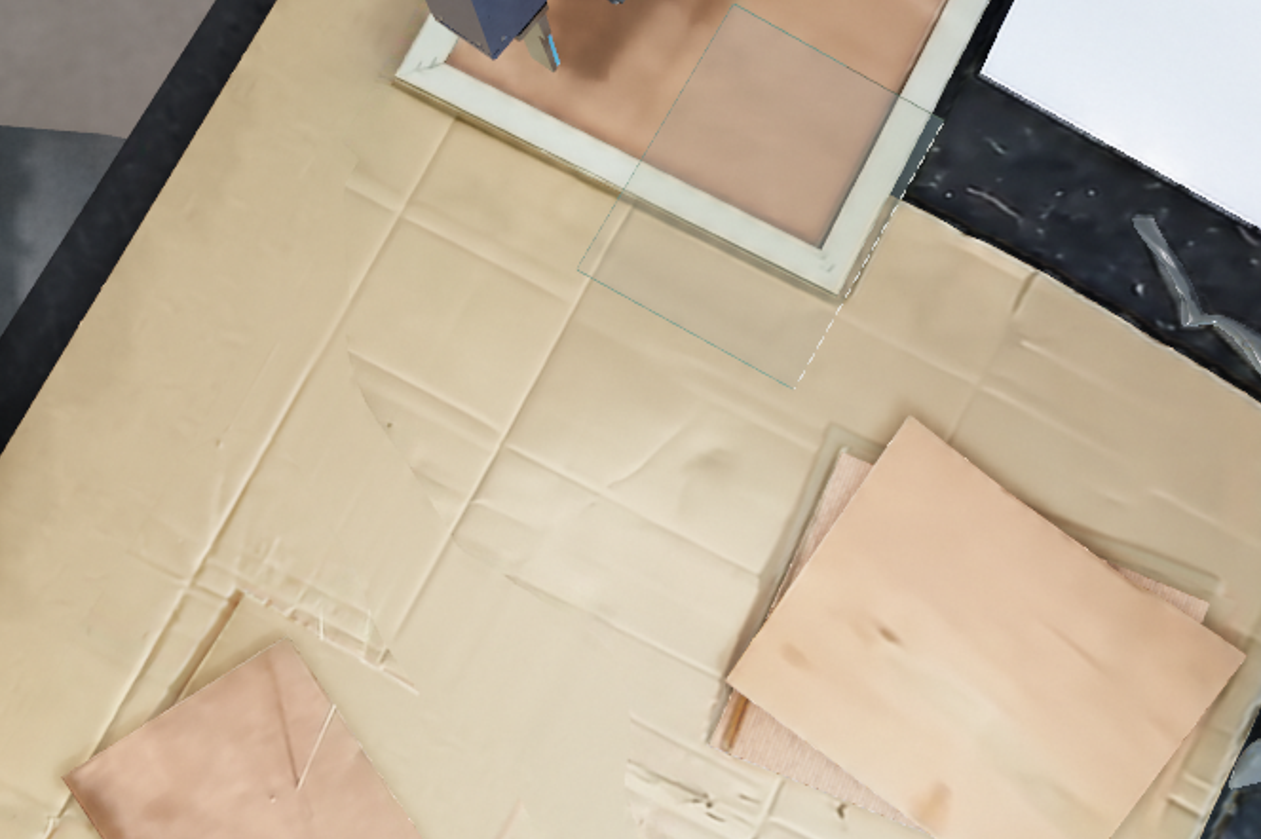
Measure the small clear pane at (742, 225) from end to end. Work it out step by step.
Real size ~ 20.0 cm
Edges: (684, 330), (835, 60)
Size in the image = sqrt((835 - 684)**2 + (330 - 60)**2) = 309 px
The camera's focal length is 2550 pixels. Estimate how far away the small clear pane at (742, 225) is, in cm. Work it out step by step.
Distance = focal length * real size / size in the image = 2550 * 20.0 / 309 = 165.0 cm
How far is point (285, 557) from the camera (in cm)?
150.6
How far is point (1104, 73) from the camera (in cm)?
158.7
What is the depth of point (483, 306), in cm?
154.8
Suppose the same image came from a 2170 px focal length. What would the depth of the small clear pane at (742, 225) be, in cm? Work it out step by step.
Distance = focal length * real size / size in the image = 2170 * 20.0 / 309 = 140.5 cm
